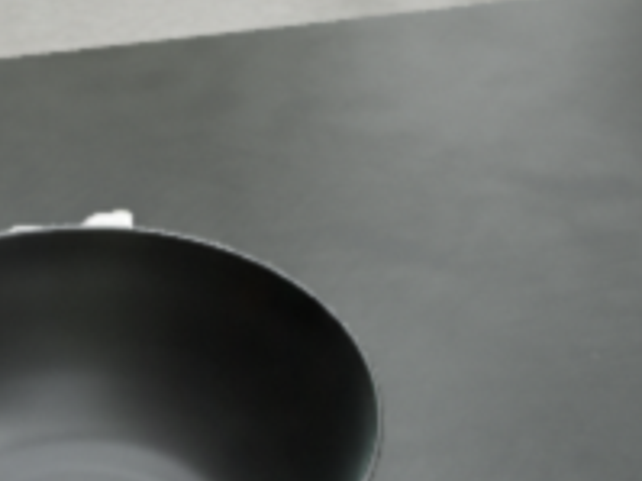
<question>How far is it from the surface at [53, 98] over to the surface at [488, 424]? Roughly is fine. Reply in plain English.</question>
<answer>The surface at [53, 98] and the surface at [488, 424] are 25 centimeters apart.</answer>
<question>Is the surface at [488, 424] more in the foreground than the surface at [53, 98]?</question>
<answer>Yes.</answer>
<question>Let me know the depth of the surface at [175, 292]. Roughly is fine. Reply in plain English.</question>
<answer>Along the camera's viewing axis, the surface at [175, 292] is 63 centimeters out.</answer>
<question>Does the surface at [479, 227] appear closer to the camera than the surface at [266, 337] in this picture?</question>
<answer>No.</answer>
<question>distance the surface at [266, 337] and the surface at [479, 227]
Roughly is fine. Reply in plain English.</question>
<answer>The straight-line distance between the surface at [266, 337] and the surface at [479, 227] is 15 centimeters.</answer>
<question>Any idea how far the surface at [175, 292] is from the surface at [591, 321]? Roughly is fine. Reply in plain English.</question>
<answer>The surface at [175, 292] and the surface at [591, 321] are 15 centimeters apart.</answer>
